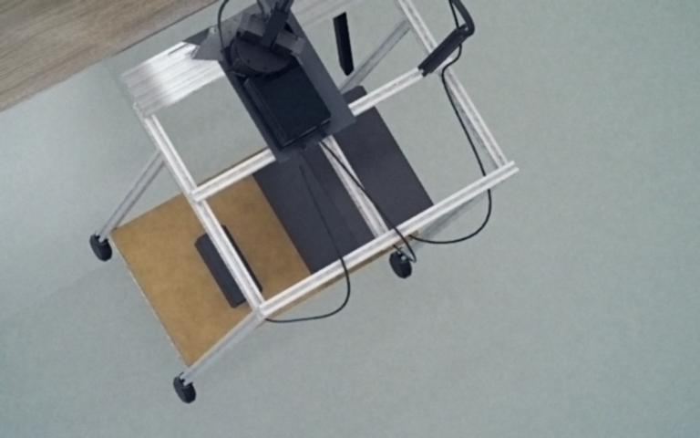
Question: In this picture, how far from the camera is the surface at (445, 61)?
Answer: approximately 4.53 m

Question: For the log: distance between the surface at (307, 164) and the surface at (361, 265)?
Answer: approximately 0.36 m

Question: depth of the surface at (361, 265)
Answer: approximately 5.00 m

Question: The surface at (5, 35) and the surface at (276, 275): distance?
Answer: approximately 0.82 m

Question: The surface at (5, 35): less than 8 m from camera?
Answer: yes

